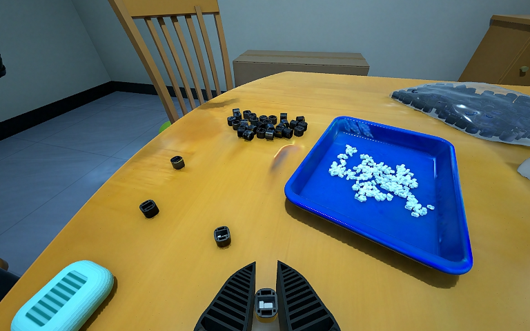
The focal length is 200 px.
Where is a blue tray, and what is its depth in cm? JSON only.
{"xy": [393, 225], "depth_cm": 20.4}
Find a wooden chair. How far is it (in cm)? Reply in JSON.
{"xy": [145, 12], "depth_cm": 71.8}
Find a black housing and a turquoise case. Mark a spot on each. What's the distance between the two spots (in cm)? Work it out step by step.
Black housing: pixel (267, 296), depth ≈ 12.4 cm
Turquoise case: pixel (70, 307), depth ≈ 13.7 cm
Offset across the image ≈ 13.8 cm
Depth offset = 13.7 - 12.4 = 1.3 cm
Straight-line distance = √(offset across the image² + depth offset²) = √(13.8² + 1.3²) = 13.9 cm
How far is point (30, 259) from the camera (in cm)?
93.2
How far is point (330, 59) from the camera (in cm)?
148.0
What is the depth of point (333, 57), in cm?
152.7
